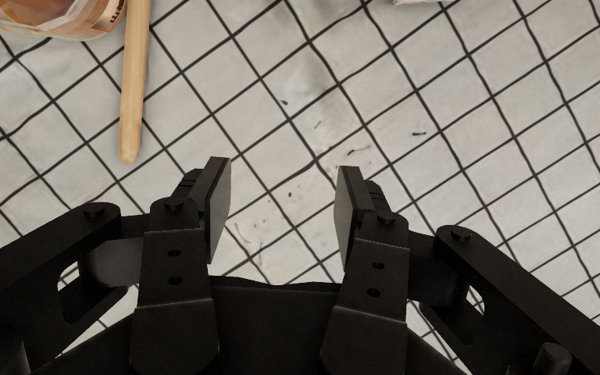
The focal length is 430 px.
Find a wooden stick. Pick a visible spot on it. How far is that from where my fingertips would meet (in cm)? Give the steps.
Where the fingertips would meet: pixel (283, 191), depth ≈ 15.4 cm
Wooden stick: pixel (130, 130), depth ≈ 31.8 cm
Forward = object depth - fingertip depth = 31.8 - 15.4 = 16.4 cm
Right of the fingertips ≈ -12.1 cm
Down from the fingertips ≈ -4.4 cm
Total distance = √(forward² + right² + down²) = √(16.4² + (-12.1)² + (-4.4)²) = 20.9 cm
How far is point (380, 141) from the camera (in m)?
0.343
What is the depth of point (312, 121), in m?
0.337
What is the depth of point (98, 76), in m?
0.323
